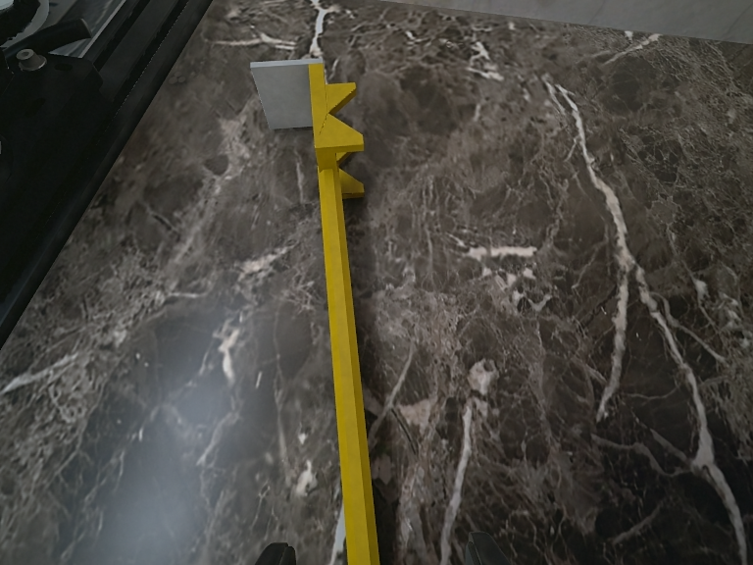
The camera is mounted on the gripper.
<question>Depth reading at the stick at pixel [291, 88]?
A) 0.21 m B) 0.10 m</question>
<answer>A) 0.21 m</answer>
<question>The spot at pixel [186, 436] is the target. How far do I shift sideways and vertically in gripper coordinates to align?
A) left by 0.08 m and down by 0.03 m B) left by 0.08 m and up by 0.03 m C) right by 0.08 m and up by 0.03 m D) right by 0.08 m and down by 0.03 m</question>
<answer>A) left by 0.08 m and down by 0.03 m</answer>
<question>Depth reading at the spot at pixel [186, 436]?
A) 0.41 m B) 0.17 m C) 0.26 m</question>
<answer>B) 0.17 m</answer>
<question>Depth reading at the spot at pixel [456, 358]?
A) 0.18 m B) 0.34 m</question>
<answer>A) 0.18 m</answer>
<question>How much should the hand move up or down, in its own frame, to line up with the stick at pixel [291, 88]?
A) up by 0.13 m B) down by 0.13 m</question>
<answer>A) up by 0.13 m</answer>
